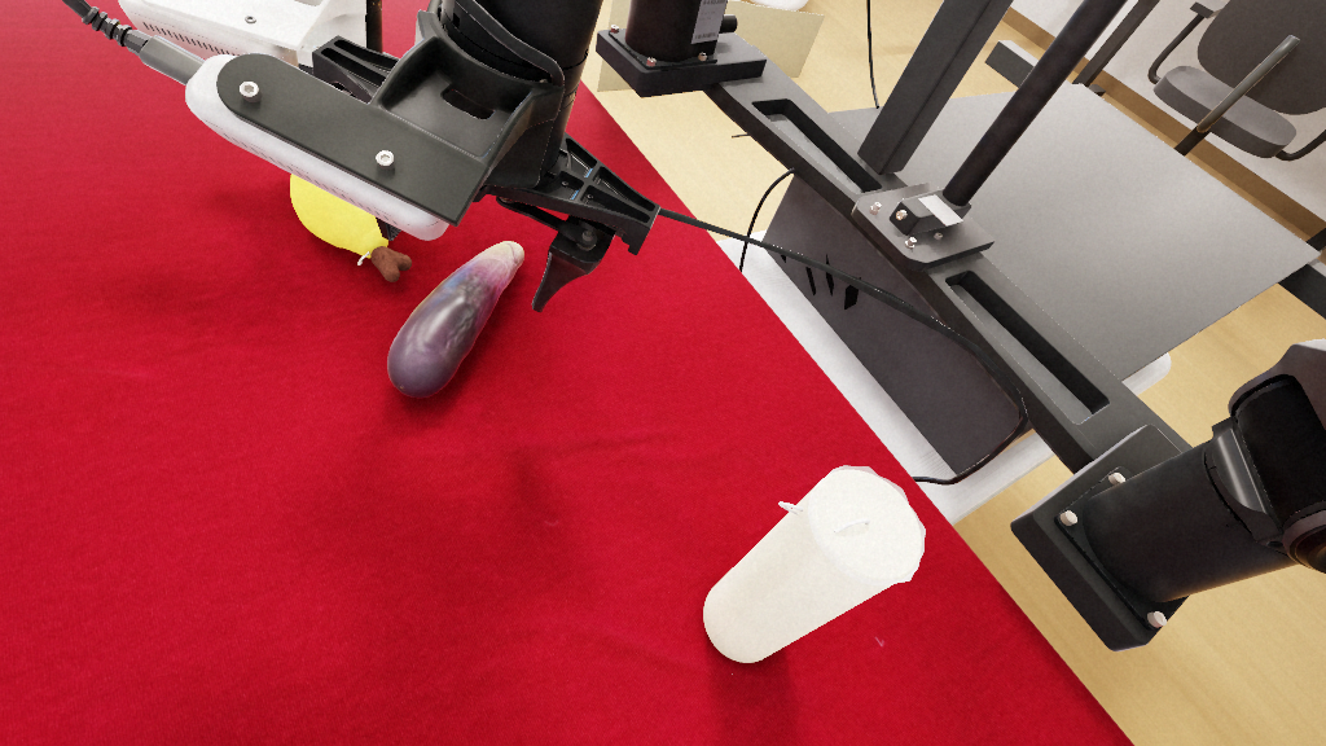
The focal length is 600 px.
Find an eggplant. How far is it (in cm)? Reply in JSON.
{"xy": [446, 320], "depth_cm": 38.1}
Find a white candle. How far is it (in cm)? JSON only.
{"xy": [789, 574], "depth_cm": 26.2}
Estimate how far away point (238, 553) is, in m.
0.318
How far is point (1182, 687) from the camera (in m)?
1.278
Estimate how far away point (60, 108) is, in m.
0.469
